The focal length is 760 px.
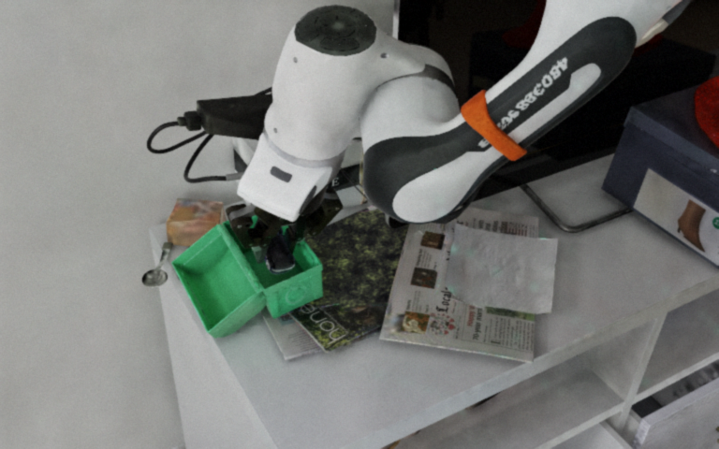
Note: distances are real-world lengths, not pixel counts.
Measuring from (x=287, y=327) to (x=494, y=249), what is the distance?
306 millimetres

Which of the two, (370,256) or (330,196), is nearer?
(330,196)

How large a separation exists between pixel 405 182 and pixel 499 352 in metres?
0.32

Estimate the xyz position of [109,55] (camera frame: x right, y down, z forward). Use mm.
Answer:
(-305, -206, 923)

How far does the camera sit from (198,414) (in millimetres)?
1143

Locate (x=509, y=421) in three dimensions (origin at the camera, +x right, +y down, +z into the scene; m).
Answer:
(0.211, 0.277, 1.066)

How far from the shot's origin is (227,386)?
2.962ft

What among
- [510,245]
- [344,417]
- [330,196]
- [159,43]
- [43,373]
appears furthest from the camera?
[43,373]

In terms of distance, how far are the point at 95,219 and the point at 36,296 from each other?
138 mm

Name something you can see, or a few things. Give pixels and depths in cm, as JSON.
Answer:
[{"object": "metal spoon", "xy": [153, 278], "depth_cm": 96.7}, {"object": "newspaper", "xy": [425, 302], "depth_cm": 93.6}]

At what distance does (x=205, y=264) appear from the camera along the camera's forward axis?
98.0cm

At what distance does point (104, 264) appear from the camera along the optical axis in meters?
1.08

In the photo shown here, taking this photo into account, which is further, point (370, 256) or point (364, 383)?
point (370, 256)

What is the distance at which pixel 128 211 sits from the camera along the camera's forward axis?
1.06m

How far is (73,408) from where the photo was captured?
47.10 inches

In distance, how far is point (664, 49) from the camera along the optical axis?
3.717 feet

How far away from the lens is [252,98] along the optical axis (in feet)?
2.73

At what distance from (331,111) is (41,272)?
564 millimetres
